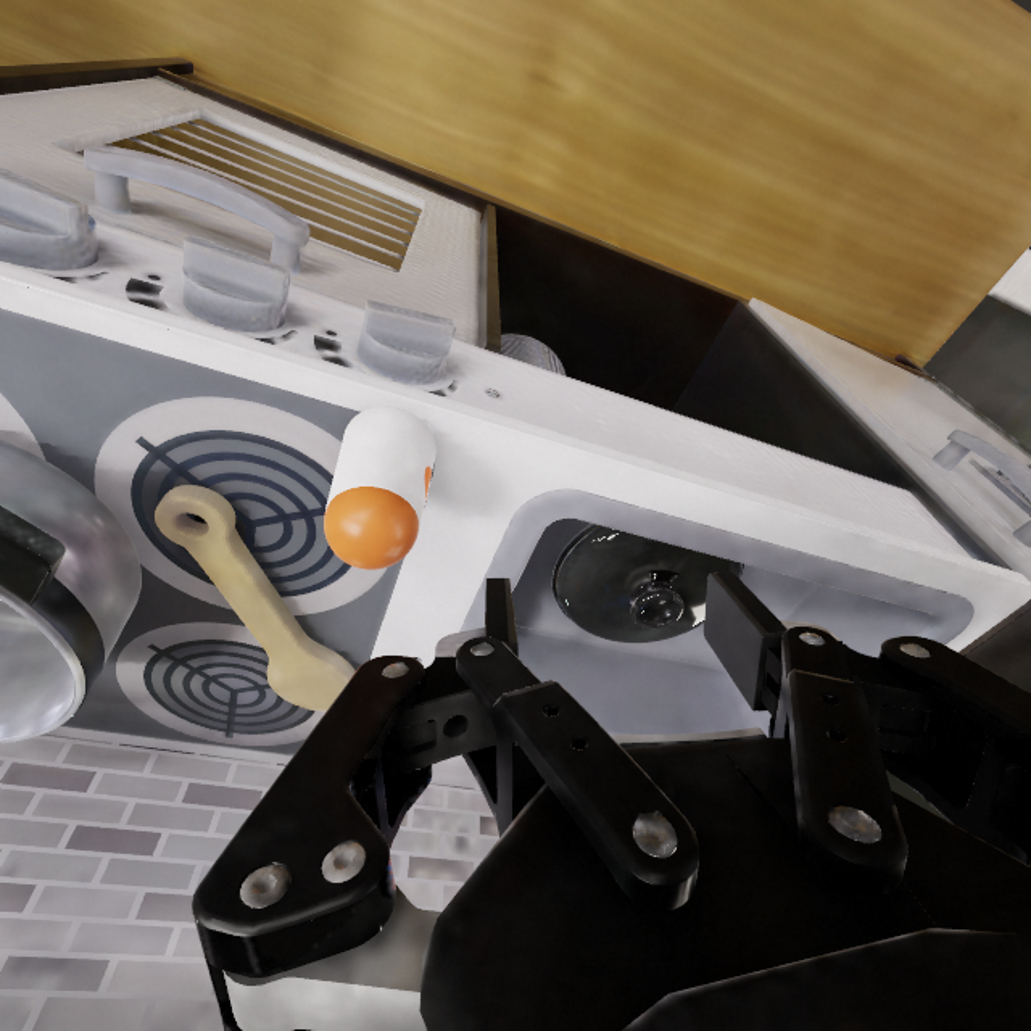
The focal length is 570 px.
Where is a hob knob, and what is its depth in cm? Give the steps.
Position in the image: (252, 284)
Opposite edges: (219, 326), (243, 253)
Size in pixels = sqrt((243 - 219)^2 + (326 - 253)^2) = 77 px
Physical size: about 3.2 cm
Depth = focal length * physical size / size in pixels = 570 * 3.2 / 77 = 23.7 cm
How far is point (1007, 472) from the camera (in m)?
0.347
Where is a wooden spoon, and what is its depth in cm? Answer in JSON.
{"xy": [297, 664], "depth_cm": 28.3}
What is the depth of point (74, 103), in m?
0.359
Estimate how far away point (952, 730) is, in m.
0.114
